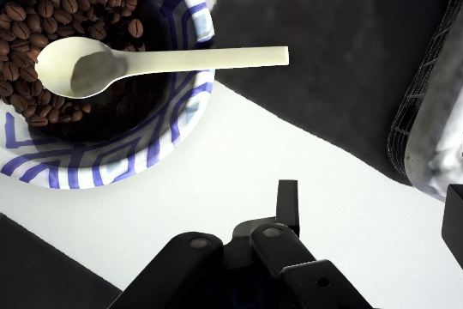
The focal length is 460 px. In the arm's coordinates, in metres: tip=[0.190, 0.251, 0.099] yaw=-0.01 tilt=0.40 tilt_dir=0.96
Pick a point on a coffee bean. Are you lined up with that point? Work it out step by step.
Coffee bean: pixel (21, 44)
Spot straight below the gripper: (281, 181)
Gap right in the image: about -0.158 m
Gap up in the image: about 0.079 m
Image right, in the arm's axes = (cos(yaw), sin(yaw)) = (cos(-0.01), sin(-0.01)) = (1.000, -0.010)
Image up, in the arm's axes = (-sin(yaw), cos(yaw)) = (0.010, 1.000)
Move = gap right * image right + gap up * image up = -0.158 * (1.000, -0.010) + 0.079 * (0.010, 1.000) = (-0.157, 0.081) m
Goal = tip + move = (0.190, 0.251) + (-0.157, 0.081) = (0.033, 0.332) m
Length of the move = sqrt((-0.157)^2 + 0.081^2) = 0.177 m
Lined up (within 0.02 m)? 0.177 >= 0.02, so no
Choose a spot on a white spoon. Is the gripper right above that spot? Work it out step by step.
White spoon: pixel (70, 75)
Spot straight below the gripper: (281, 181)
Gap right in the image: about -0.133 m
Gap up in the image: about 0.064 m
Image right, in the arm's axes = (cos(yaw), sin(yaw)) = (cos(-0.01), sin(-0.01)) = (1.000, -0.010)
Image up, in the arm's axes = (-sin(yaw), cos(yaw)) = (0.010, 1.000)
Move = gap right * image right + gap up * image up = -0.133 * (1.000, -0.010) + 0.064 * (0.010, 1.000) = (-0.132, 0.065) m
Goal = tip + move = (0.190, 0.251) + (-0.132, 0.065) = (0.058, 0.316) m
Length of the move = sqrt((-0.132)^2 + 0.065^2) = 0.147 m
Lined up (within 0.02 m)? 0.147 >= 0.02, so no
